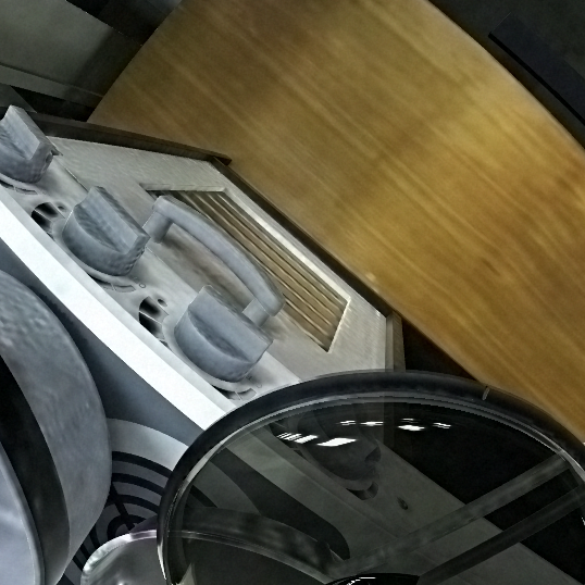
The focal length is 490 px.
Looking through the camera, pixel 216,318 is about 21 centimetres away.
In the depth comparison of the hob knob at 109,224 and the dark pot lid at 463,532, the closer one is the dark pot lid.
Between pixel 91,515 and pixel 121,209, the object deeper in the scene is pixel 121,209.
